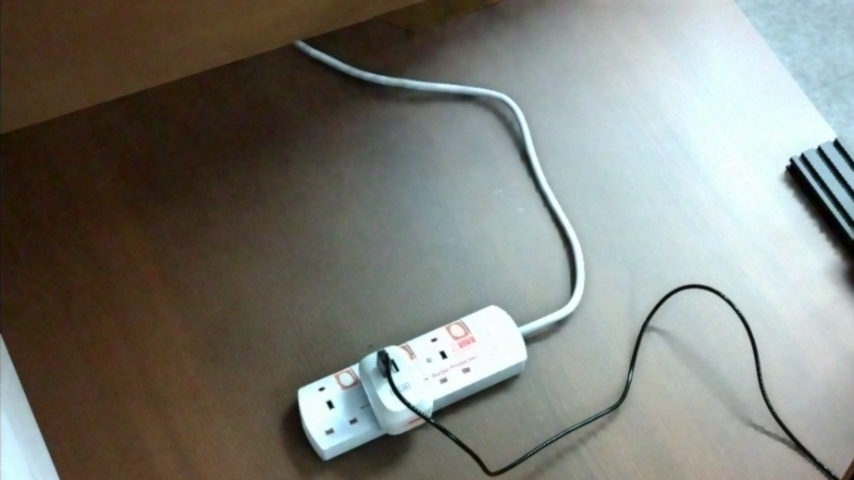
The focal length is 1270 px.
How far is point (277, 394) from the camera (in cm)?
110.5
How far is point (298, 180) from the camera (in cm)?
120.4
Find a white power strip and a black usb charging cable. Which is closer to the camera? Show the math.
White power strip: at (452, 352), depth ≈ 110.5 cm
Black usb charging cable: at (395, 390), depth ≈ 96.8 cm
Compare the depths: 96.8 < 110.5
Closer to the camera: black usb charging cable
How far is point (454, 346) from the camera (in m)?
1.108
